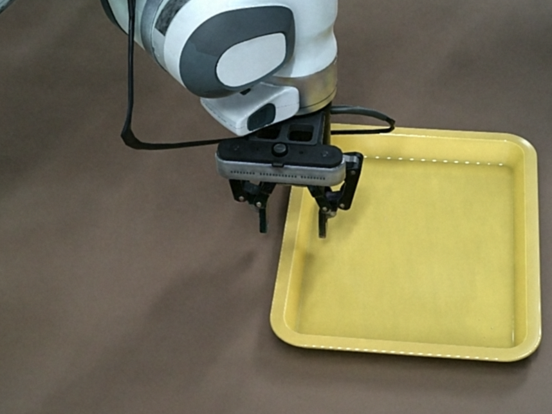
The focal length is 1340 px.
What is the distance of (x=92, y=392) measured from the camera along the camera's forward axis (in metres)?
1.305

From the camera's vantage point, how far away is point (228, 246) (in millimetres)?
1444

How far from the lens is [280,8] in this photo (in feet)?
3.826

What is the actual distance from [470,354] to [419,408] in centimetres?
7.1

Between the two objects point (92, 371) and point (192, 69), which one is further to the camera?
point (92, 371)

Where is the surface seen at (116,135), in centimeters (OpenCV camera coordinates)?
(-18.9, -8.4, 158.6)

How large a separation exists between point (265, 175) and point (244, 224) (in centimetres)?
22.2

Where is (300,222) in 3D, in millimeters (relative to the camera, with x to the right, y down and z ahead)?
(26, 16, 1425)

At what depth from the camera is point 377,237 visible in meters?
1.440

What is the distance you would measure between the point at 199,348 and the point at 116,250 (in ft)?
0.558

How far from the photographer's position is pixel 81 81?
1664mm

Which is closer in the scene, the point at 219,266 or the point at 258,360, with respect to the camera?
the point at 258,360

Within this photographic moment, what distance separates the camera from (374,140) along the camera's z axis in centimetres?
152.5

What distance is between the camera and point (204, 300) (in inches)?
54.65

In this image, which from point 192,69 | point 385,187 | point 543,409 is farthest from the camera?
point 385,187

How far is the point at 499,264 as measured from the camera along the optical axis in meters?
1.404

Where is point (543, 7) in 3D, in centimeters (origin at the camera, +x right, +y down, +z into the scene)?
(34.8, -25.9, 174.4)

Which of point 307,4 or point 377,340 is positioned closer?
point 307,4

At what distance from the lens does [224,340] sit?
53.02 inches

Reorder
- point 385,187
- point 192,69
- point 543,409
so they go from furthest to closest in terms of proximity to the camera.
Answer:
point 385,187, point 543,409, point 192,69

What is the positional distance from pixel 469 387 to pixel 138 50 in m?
0.664

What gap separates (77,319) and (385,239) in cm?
33.6

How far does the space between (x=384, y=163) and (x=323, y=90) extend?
0.288 meters
